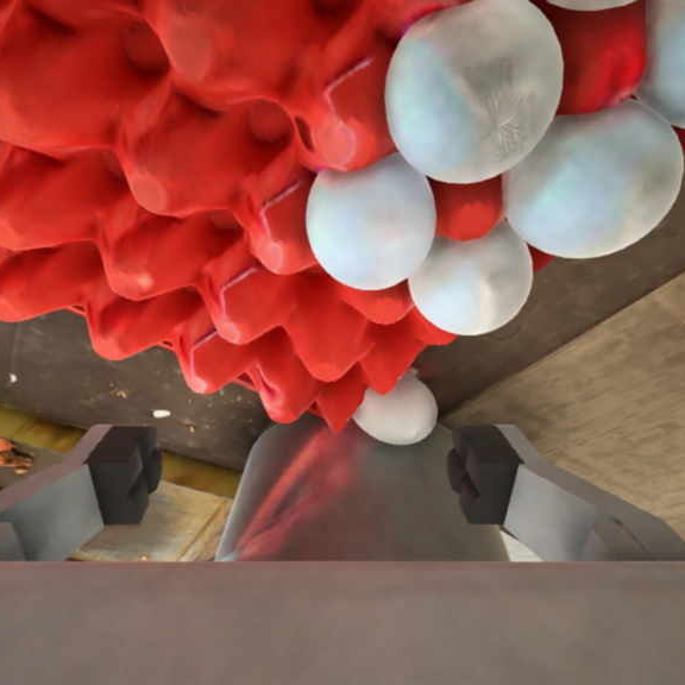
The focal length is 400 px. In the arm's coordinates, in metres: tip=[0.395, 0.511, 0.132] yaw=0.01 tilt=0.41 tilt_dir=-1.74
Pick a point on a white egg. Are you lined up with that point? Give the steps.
White egg: pixel (489, 111)
Going straight down, the gripper lands at: (322, 260)
Gap right in the image ≈ 0.038 m
Gap up in the image ≈ 0.067 m
Image right, in the arm's axes = (cos(yaw), sin(yaw)) = (cos(0.01), sin(0.01)) = (1.000, 0.010)
Image up, in the arm's axes = (-sin(yaw), cos(yaw)) = (-0.010, 1.000)
Move = gap right × image right + gap up × image up = 0.038 × (1.000, 0.010) + 0.067 × (-0.010, 1.000) = (0.037, 0.067) m
Target = tip + move = (0.395, 0.511) + (0.037, 0.067) = (0.432, 0.578) m
Length of the move = √(0.037² + 0.067²) = 0.077 m
Lined up (within 0.02 m)? 0.077 ≥ 0.02, so no
